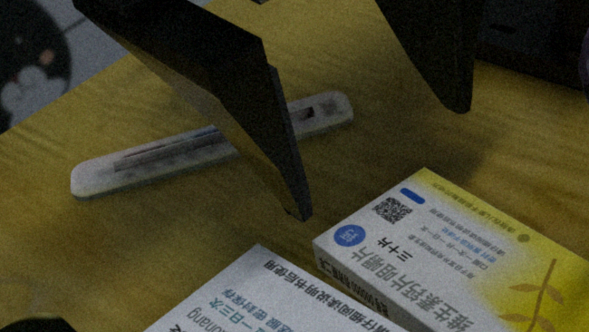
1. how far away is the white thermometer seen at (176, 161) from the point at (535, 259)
approx. 0.19 m
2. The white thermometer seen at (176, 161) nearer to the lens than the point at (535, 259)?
no
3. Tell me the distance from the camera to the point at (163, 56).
approx. 0.33 m
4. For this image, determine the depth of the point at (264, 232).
approx. 0.43 m
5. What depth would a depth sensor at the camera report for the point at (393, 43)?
approx. 0.53 m
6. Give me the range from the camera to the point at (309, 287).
approx. 0.36 m
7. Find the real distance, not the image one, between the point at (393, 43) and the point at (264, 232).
approx. 0.16 m
